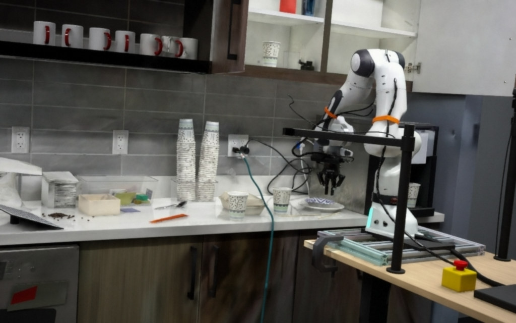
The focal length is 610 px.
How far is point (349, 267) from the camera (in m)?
2.824
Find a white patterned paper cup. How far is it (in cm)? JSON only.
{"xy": [269, 60], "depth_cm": 280.8}
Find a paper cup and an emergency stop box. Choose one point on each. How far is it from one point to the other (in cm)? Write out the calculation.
Paper cup: at (236, 213), depth ≈ 251.2 cm
Emergency stop box: at (452, 277), depth ≈ 175.4 cm
Gap across the image ≈ 66.2 cm
Depth gap = 251.2 − 175.4 = 75.8 cm
Distance = √(gap across the image² + depth gap²) = √(66.2² + 75.8²) = 100.6 cm
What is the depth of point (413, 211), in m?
2.881
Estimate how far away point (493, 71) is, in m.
2.802
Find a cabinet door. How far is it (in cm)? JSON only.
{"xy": [235, 34], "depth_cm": 215.0}
